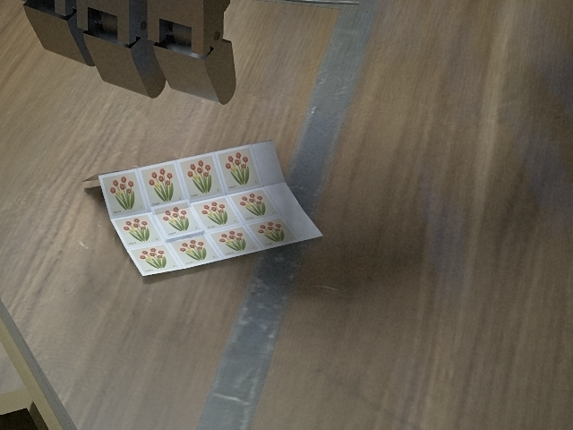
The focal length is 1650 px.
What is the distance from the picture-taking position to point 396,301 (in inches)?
32.57

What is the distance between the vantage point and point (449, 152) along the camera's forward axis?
3.118 feet

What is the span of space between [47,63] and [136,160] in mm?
133

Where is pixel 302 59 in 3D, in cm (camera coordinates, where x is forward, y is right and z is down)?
(104.3, 1.0, -9.8)

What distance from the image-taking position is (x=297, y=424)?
2.450 ft

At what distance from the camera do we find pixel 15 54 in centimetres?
104.2

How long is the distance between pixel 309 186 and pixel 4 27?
0.273 meters

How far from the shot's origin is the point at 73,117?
976 millimetres

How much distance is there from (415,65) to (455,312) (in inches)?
10.26

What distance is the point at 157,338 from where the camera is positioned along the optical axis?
2.619ft

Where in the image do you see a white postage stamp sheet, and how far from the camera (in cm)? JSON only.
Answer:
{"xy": [234, 179], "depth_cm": 89.7}

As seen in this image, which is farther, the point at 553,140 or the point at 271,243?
the point at 553,140

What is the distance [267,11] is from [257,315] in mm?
341

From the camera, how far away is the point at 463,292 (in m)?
0.835

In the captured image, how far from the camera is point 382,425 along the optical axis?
2.450 feet

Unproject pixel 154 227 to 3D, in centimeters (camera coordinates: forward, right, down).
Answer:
(86.9, -6.9, 0.6)

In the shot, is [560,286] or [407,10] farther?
[407,10]

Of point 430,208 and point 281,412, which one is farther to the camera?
point 430,208
